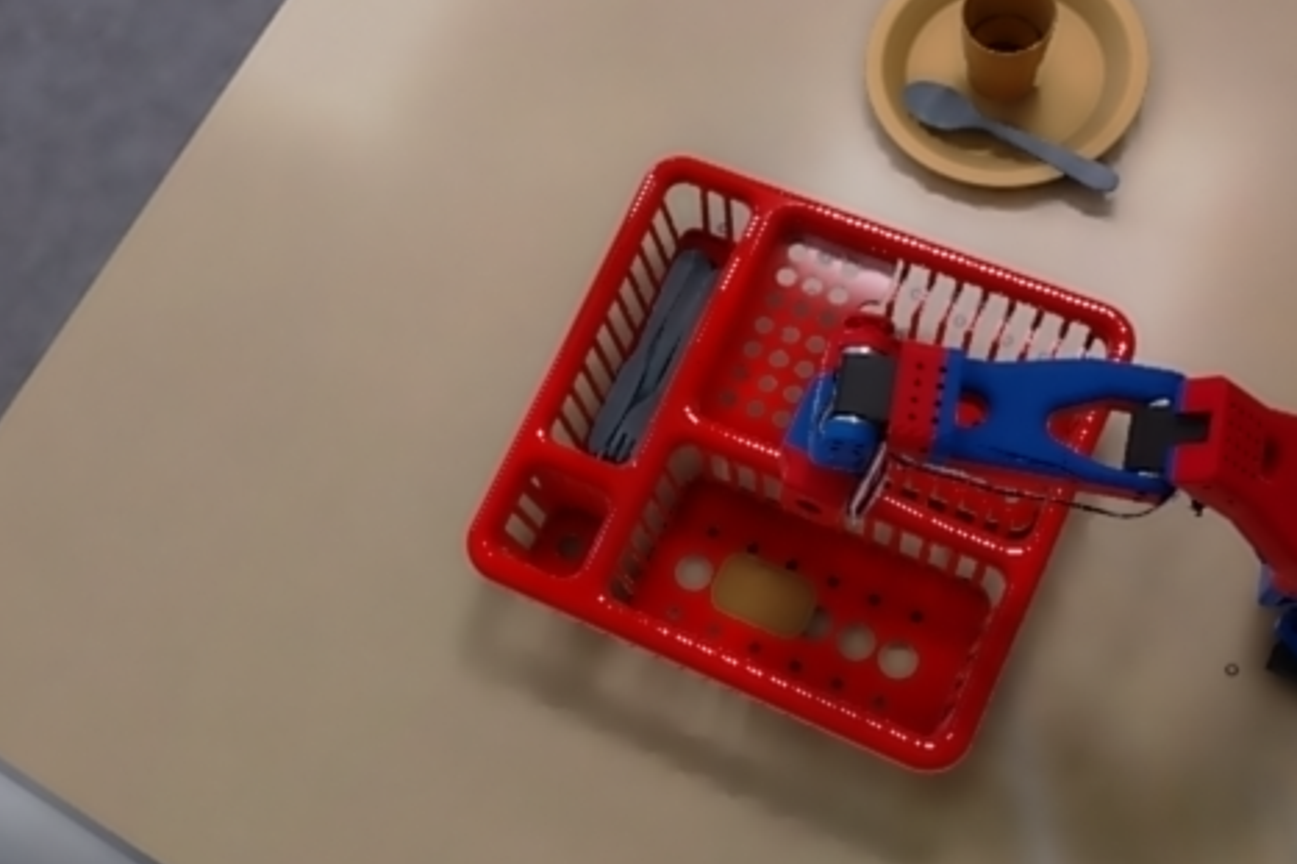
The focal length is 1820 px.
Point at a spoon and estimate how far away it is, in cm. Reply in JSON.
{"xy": [1101, 179], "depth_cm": 105.7}
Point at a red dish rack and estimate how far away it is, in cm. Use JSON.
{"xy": [959, 604], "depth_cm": 100.5}
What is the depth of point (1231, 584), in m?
0.987
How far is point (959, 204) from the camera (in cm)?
108.9
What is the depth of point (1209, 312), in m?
1.039
